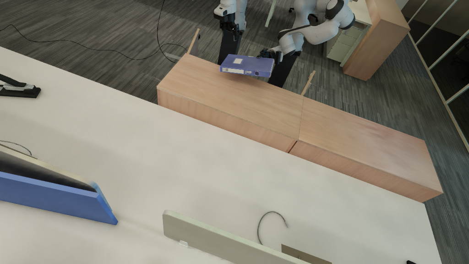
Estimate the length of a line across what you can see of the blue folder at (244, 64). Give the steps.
Physical size ≈ 32.4 cm
Endpoints: (222, 62), (272, 68)
Apparent size = √((272 − 222)² + (68 − 62)²) = 50 px
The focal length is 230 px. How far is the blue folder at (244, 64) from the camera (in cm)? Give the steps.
Depth = focal length × physical size ÷ apparent size = 230 × 32.4 ÷ 50 = 149.0 cm
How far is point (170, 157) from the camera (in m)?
1.246
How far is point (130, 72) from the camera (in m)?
2.653
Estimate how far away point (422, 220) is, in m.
1.346
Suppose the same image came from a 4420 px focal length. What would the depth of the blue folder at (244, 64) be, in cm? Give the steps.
Depth = focal length × physical size ÷ apparent size = 4420 × 32.4 ÷ 50 = 2864.2 cm
